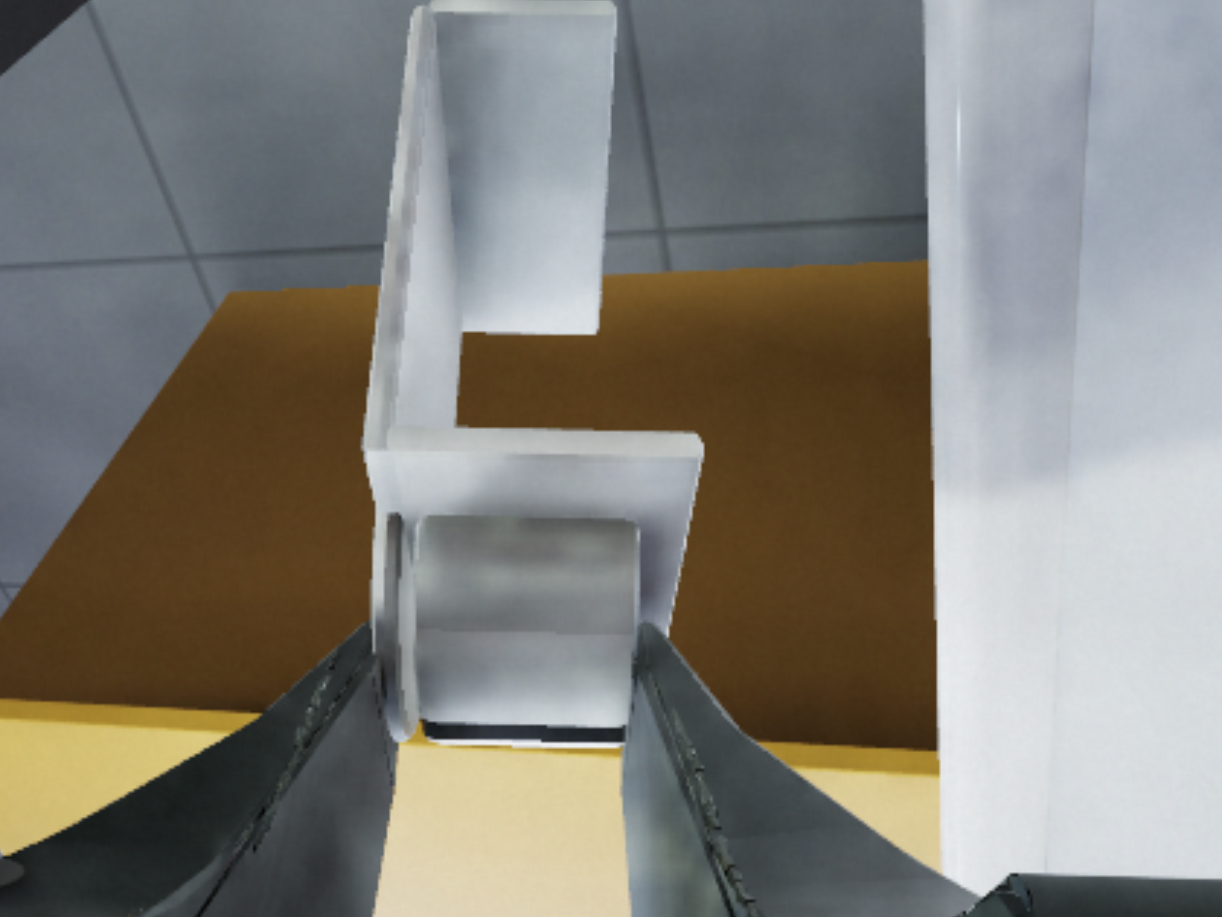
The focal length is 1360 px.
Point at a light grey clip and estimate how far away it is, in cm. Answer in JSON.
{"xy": [501, 618], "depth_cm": 13.1}
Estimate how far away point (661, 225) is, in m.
1.627
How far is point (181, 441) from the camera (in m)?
1.586
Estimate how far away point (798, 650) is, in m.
1.160
